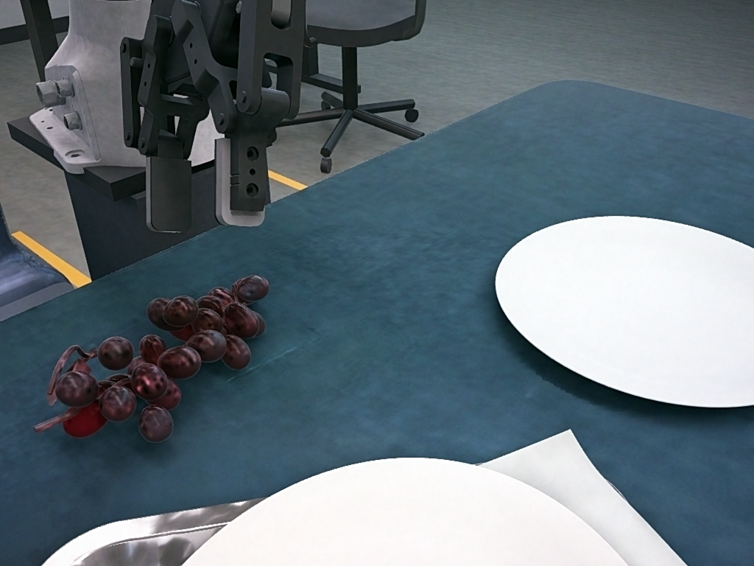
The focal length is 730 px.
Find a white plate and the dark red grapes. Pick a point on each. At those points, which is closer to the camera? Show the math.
White plate: at (696, 286), depth ≈ 49.6 cm
Dark red grapes: at (90, 418), depth ≈ 35.3 cm
Compare the depths: 35.3 < 49.6
Closer: dark red grapes
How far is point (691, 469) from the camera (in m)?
0.36
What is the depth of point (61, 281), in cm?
62.0
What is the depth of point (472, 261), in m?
0.53
